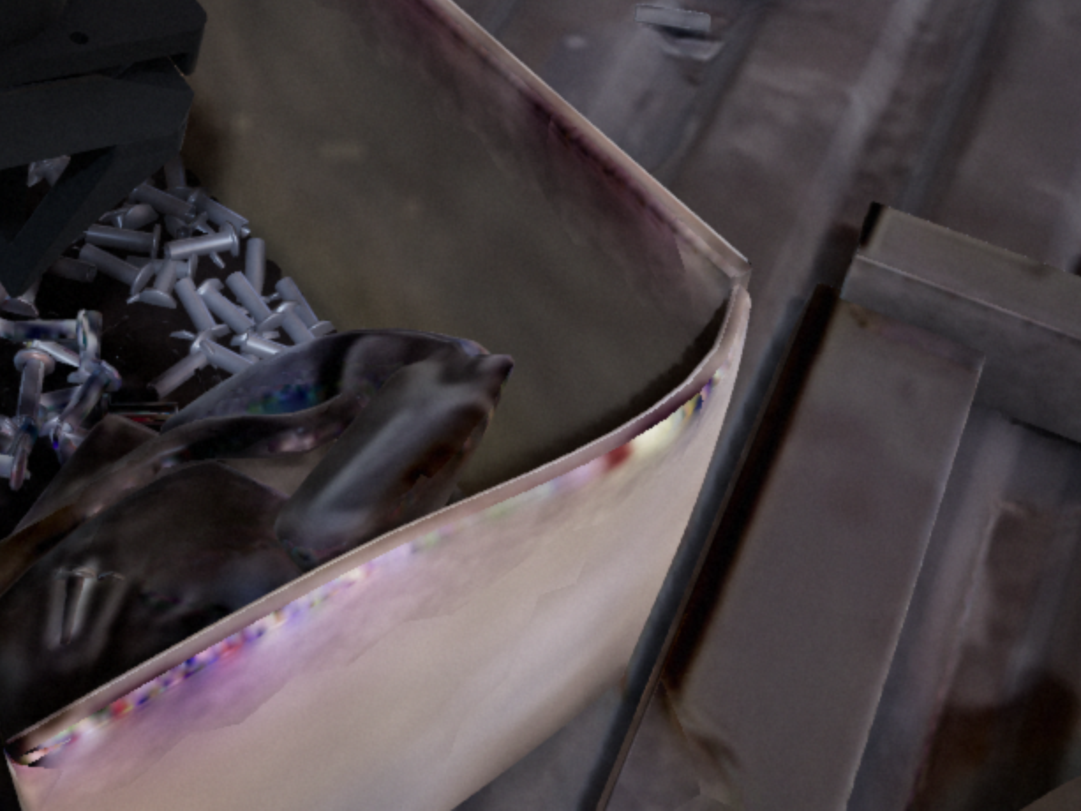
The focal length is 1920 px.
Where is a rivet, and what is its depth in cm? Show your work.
Position in the image: (71, 327)
Opposite edges: (14, 330), (87, 330)
Size in the image = 87 - 14 = 73 px
Physical size: about 2.2 cm
Depth = focal length * physical size / size in the image = 1920 * 2.2 / 73 = 57.9 cm
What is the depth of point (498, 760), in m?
0.507
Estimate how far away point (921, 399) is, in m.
0.577
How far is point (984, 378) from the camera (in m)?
0.599
